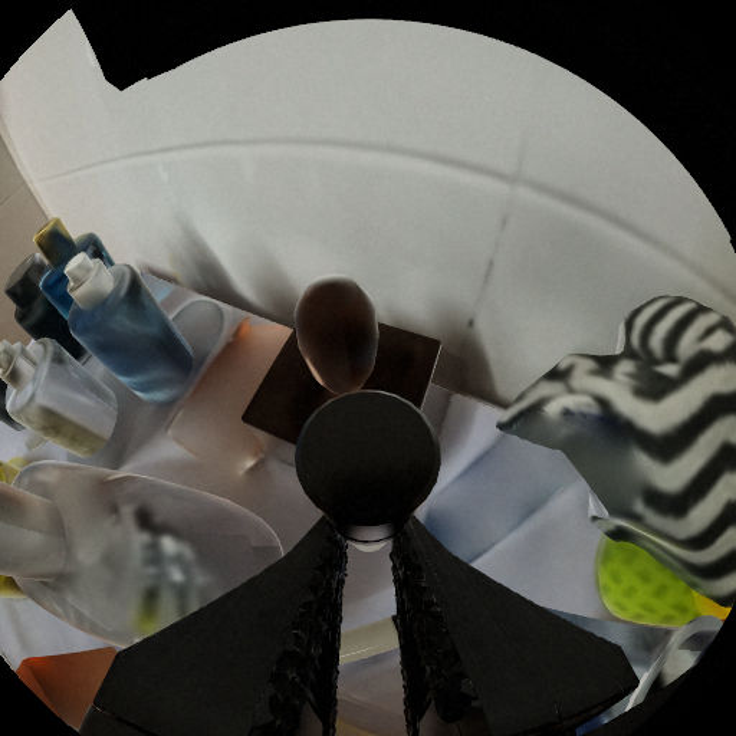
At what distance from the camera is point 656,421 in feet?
0.21

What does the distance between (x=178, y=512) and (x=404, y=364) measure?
0.10 metres

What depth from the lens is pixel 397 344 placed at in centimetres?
13.8

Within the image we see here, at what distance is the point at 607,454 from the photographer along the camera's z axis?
0.251 ft

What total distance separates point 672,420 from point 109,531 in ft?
0.56

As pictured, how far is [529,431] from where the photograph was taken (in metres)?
0.12

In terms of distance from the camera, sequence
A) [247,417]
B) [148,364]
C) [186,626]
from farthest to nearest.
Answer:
[148,364] → [247,417] → [186,626]

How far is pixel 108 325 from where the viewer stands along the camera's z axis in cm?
12.3

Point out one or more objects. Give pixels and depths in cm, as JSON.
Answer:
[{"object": "blue bottle", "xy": [145, 341], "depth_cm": 14.8}, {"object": "black cap", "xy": [394, 469], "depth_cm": 3.6}, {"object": "clear bottle", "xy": [59, 396], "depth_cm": 12.4}]

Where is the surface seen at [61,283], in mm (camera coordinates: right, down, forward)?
(-202, -55, 137)

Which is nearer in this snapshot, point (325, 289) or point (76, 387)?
point (325, 289)

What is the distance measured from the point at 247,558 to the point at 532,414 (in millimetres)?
118

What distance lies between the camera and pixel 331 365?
9.6cm

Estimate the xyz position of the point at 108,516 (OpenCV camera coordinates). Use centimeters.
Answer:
(-8.3, 4.7, 7.1)

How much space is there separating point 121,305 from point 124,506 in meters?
0.10

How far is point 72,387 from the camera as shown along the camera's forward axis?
5.33 inches

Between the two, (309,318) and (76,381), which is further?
(76,381)

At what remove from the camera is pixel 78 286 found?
110mm
